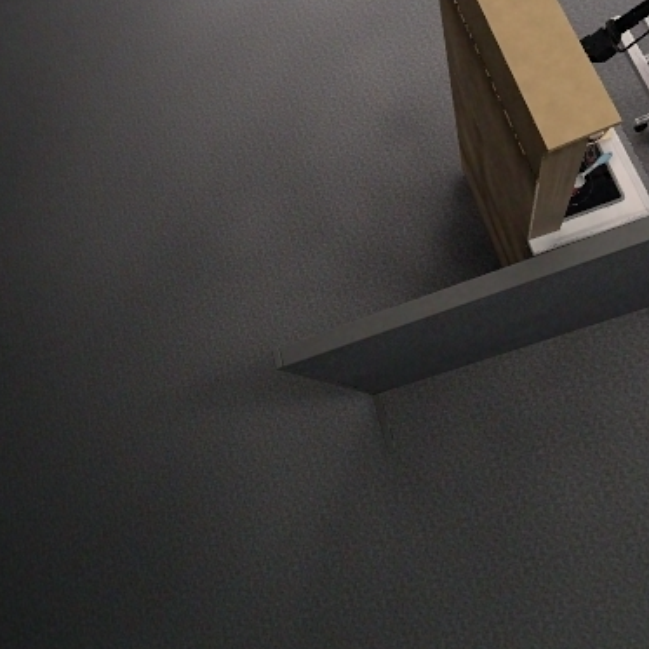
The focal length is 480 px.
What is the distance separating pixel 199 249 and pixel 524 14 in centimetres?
172.8

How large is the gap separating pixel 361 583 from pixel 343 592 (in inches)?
2.83

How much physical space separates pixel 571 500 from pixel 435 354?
0.72 metres

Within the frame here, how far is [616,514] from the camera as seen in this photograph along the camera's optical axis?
1.49 metres

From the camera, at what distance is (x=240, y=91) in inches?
92.82

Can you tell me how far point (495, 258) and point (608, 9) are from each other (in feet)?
3.65

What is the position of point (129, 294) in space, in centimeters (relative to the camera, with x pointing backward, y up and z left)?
(-232.5, 14.1, 91.0)

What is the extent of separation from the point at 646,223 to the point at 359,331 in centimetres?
56.8

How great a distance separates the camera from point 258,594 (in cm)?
183.5

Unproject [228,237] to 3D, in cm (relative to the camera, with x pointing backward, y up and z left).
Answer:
(-220.5, 39.5, 43.0)

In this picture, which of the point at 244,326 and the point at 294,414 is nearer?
the point at 294,414

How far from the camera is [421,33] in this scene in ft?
6.84

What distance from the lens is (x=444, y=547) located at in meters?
1.65

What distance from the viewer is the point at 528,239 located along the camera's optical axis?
3.679 feet

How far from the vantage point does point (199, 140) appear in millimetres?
2381

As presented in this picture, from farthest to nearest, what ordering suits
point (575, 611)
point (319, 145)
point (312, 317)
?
point (319, 145) → point (312, 317) → point (575, 611)

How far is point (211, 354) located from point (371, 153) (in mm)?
1099

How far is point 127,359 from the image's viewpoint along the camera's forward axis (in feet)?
7.39

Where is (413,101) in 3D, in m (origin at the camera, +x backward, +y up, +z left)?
(-2.032, 0.957, -0.381)

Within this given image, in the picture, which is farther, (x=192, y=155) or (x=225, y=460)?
(x=192, y=155)

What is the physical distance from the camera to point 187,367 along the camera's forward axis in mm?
2138

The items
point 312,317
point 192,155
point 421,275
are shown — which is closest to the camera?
point 421,275

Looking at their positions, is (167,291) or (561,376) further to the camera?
(167,291)
